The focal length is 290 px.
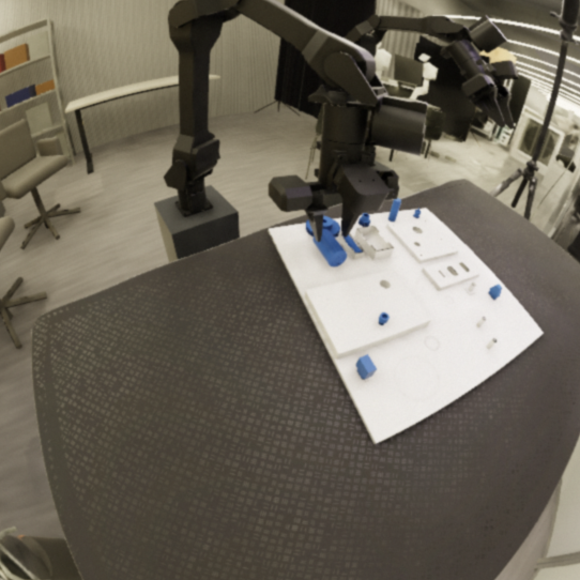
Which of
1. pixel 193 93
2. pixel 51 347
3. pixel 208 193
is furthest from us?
pixel 208 193

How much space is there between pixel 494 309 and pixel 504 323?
31 mm

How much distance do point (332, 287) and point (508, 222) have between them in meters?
0.63

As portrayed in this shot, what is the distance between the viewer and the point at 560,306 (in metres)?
0.43

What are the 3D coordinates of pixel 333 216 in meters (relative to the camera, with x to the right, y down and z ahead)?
(0.086, -0.145, 0.560)

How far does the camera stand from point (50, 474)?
0.659 ft

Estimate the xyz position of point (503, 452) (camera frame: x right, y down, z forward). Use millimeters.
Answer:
(266, 207, 257)

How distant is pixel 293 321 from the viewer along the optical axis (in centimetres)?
38.4

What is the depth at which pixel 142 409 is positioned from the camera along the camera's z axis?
282mm

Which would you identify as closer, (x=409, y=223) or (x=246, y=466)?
(x=246, y=466)

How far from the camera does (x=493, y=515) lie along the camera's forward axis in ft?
0.67

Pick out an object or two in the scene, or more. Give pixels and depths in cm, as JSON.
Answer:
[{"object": "white task board", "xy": [426, 331], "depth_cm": 37.6}, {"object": "light stand", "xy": [532, 187], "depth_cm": 70.4}]

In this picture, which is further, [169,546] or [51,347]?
[51,347]

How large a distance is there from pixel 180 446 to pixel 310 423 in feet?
0.47

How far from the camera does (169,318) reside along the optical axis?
1.217 feet

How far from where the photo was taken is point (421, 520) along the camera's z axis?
215 mm

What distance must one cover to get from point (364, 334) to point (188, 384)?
0.720 feet

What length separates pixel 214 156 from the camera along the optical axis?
47.4 centimetres
